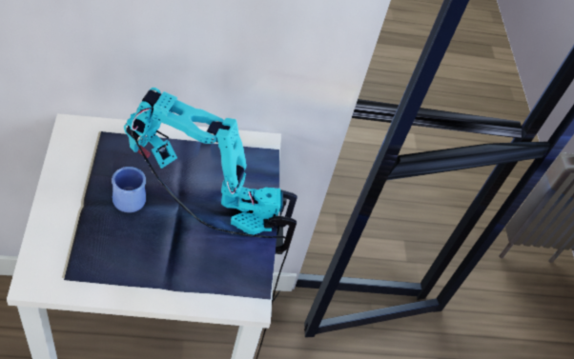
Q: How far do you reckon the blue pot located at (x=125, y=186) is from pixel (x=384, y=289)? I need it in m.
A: About 1.10 m, straight-line.
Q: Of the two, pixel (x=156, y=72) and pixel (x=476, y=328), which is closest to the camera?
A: pixel (x=156, y=72)
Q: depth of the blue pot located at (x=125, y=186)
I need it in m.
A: Roughly 1.47 m from the viewpoint.
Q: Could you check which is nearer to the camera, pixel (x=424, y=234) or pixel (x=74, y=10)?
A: Looks like pixel (x=74, y=10).
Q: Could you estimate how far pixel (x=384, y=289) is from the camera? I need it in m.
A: Approximately 2.27 m.
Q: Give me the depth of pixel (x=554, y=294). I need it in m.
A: Looks like 2.41 m.
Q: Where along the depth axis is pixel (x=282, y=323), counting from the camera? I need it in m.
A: 2.17 m or so.
